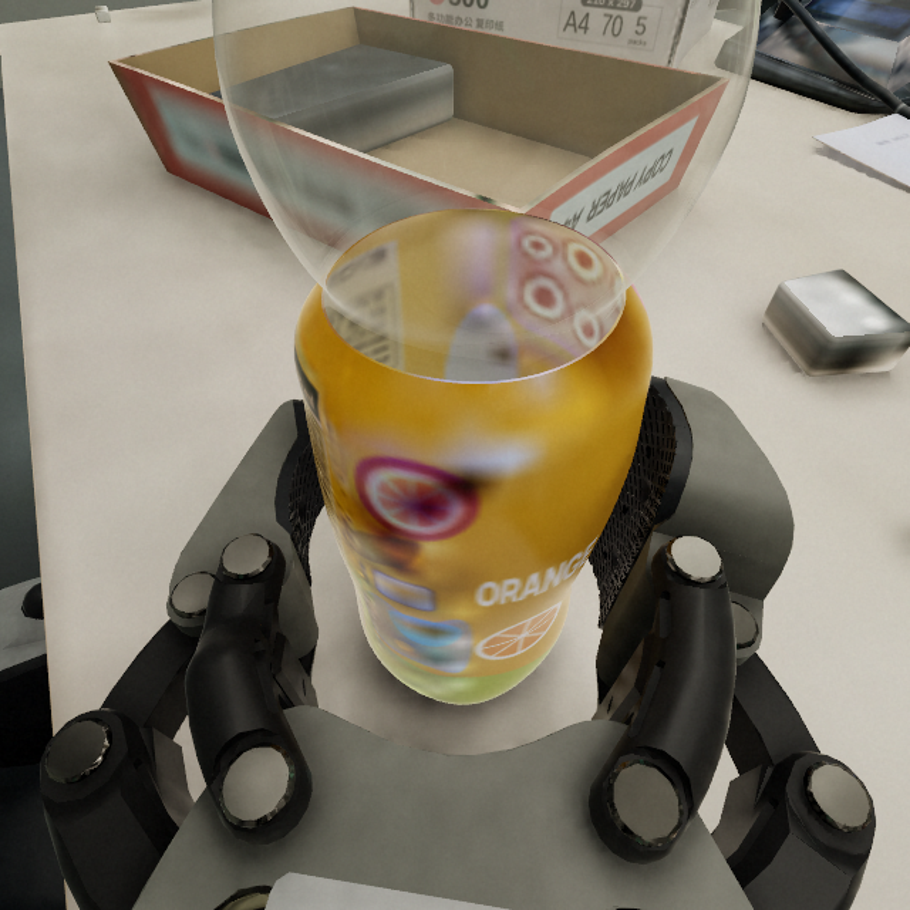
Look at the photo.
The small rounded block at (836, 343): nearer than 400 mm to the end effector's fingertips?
Yes
